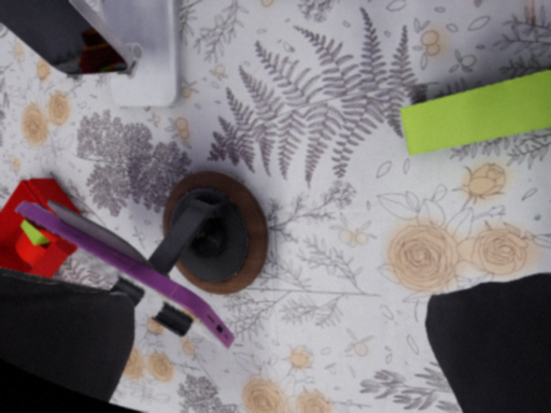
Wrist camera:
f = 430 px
which of the phone stand at <207, 205> and the green block at <511, 97> does the camera see from farther away
=> phone stand
which of the spot at pixel <447, 181> and the spot at pixel <158, 25> does the camera see from farther away
=> spot at pixel <158, 25>
which of the spot at pixel <216, 61> and the spot at pixel <400, 221> does the camera see from farther away
=> spot at pixel <216, 61>
From where this photo was taken, how far away is the spot at pixel <365, 232> in meters?
=> 0.269
Depth of the spot at pixel <309, 38> from the viewer in meters?
=> 0.265
